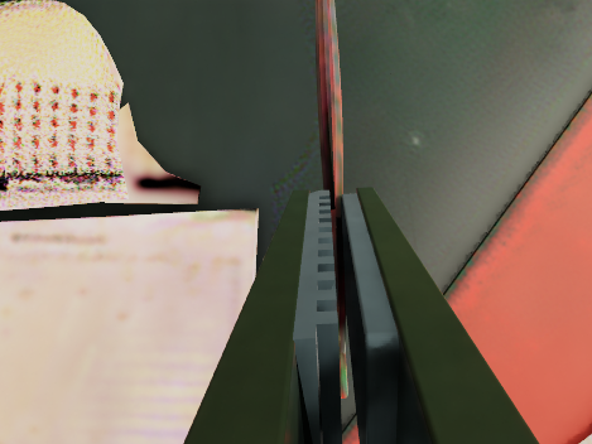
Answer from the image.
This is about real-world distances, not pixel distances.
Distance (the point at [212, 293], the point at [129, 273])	4 centimetres
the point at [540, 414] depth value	18 centimetres
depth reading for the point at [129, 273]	19 centimetres
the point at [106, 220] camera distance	20 centimetres
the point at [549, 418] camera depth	18 centimetres
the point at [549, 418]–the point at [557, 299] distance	6 centimetres
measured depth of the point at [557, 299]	18 centimetres
